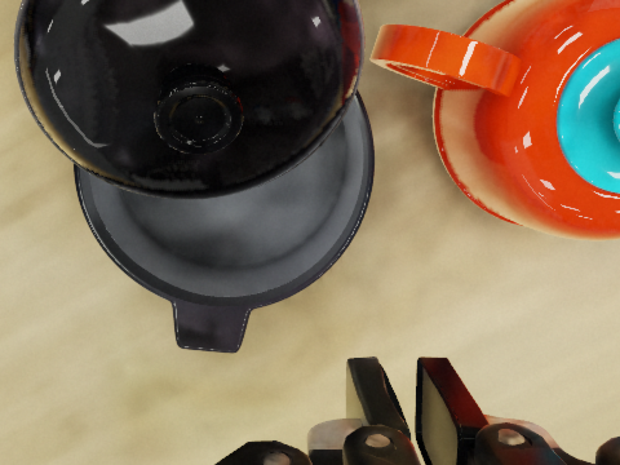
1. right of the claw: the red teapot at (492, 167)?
Yes
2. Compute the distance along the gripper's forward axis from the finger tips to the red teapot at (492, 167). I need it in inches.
4.6
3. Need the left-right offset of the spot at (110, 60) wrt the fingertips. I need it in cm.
left: 8.3
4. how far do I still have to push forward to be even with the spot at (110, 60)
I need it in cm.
8.8
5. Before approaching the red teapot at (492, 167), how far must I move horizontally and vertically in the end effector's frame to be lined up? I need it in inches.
right: 2.3, up: 1.5
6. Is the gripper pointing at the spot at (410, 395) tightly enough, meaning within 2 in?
No
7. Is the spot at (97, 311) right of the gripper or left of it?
left
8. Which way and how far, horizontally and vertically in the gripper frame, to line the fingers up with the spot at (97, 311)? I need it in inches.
left: 4.6, down: 1.7
